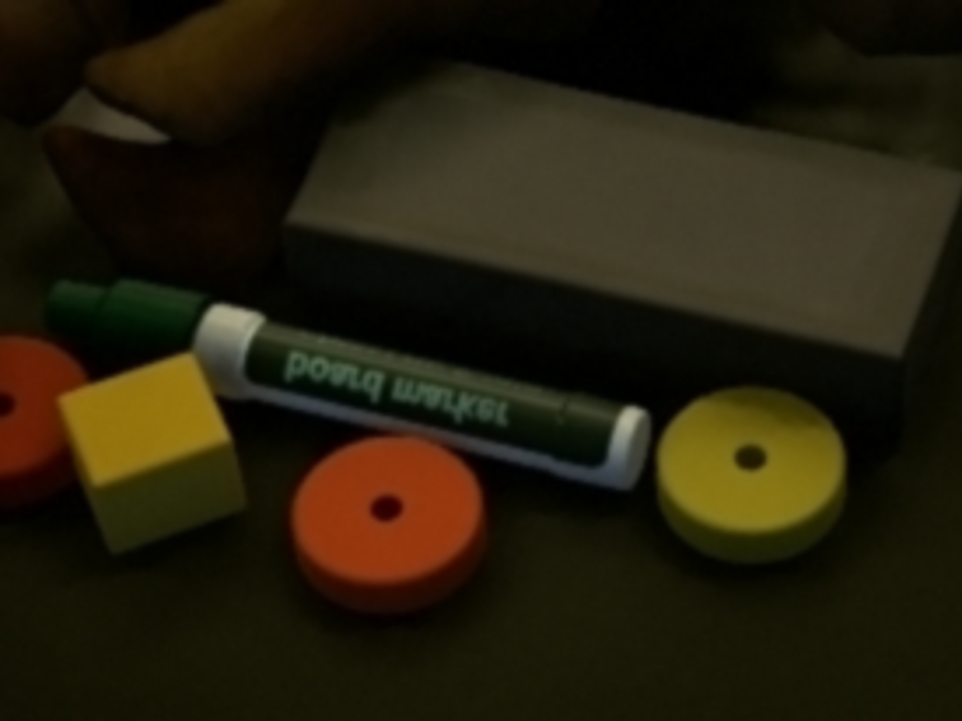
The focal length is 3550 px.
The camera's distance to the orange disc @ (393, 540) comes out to 67 cm.
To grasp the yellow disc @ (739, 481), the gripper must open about 4 cm.
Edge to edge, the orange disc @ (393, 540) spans 4 cm.
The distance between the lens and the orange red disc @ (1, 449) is 69 cm.
